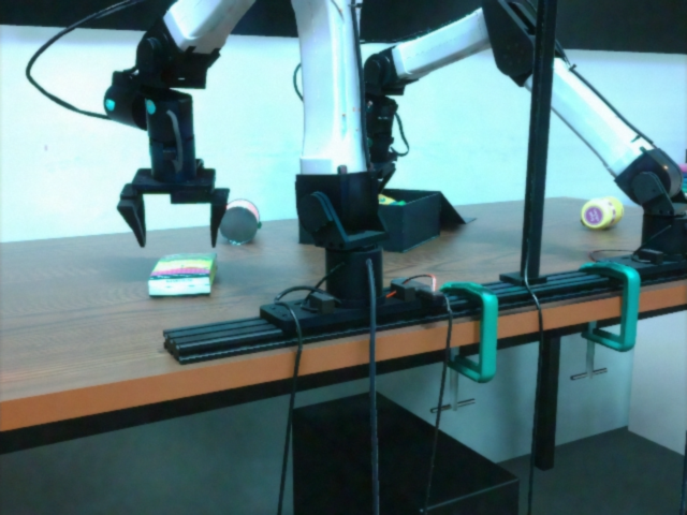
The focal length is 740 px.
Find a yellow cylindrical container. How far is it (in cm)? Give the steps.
Position in the image: (605, 215)
Opposite edges: (598, 198), (604, 227)
Apparent size = √((604 - 598)² + (227 - 198)²) = 30 px
True size ≈ 5.7 cm
Distance from the camera = focal length × true size / apparent size = 740 × 5.7 / 30 = 140.6 cm
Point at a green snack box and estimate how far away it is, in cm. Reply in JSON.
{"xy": [188, 281], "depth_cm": 93.7}
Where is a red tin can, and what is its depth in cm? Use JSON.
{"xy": [244, 217], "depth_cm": 129.8}
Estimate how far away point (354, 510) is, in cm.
121.6
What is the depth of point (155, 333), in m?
0.796
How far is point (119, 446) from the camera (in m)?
1.550
